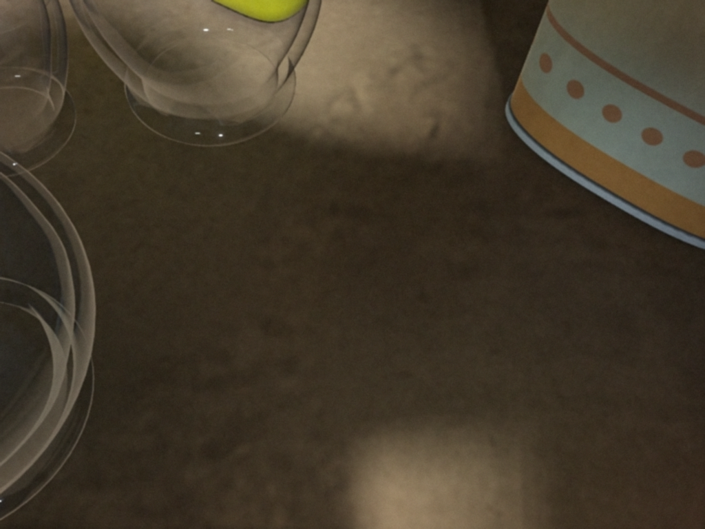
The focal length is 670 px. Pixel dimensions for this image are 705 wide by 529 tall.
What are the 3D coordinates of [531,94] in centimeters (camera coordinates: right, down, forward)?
(6.1, -5.8, 22.8)

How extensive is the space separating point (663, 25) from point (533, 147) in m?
0.066

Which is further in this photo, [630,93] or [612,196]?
[612,196]

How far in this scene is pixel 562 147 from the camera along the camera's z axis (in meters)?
0.229

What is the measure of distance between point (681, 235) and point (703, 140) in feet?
0.130

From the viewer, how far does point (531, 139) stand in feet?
0.780

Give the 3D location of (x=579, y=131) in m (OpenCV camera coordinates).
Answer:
(0.074, -0.043, 0.220)

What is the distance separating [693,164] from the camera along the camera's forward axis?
20.1cm

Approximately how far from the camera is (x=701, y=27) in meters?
0.172

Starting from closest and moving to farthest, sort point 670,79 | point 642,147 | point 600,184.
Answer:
point 670,79
point 642,147
point 600,184

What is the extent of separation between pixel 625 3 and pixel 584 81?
2.9 cm

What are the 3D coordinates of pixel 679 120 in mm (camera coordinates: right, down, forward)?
(95, -42, 194)

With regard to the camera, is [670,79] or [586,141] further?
[586,141]

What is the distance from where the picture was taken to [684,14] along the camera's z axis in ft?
0.567

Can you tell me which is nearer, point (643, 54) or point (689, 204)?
point (643, 54)

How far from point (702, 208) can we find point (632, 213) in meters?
0.022

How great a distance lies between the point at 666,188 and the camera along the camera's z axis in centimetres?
21.3

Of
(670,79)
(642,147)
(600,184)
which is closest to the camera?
(670,79)

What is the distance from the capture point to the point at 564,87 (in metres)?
0.214

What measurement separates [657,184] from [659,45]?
0.048 metres

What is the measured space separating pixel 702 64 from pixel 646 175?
0.043 meters

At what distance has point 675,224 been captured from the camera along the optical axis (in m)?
0.221

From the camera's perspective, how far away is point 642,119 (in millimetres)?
201
